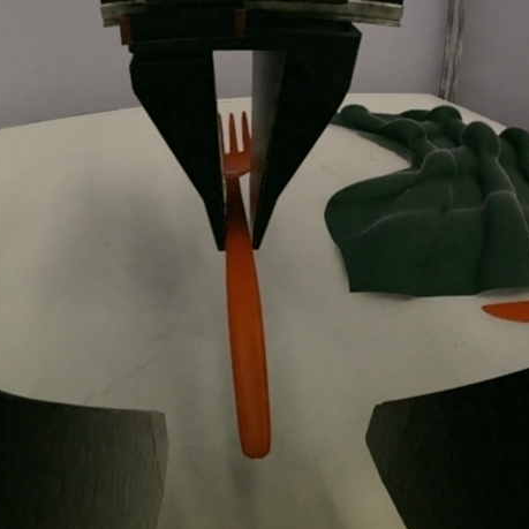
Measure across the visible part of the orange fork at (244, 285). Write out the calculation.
Actual size ≈ 1.1 cm
Opposite edges: (226, 287), (259, 284)
Size in the image = √((259 - 226)² + (287 - 284)²) = 33 px
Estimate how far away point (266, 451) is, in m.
0.087
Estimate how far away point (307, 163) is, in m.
0.351
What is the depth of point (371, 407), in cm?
13.6
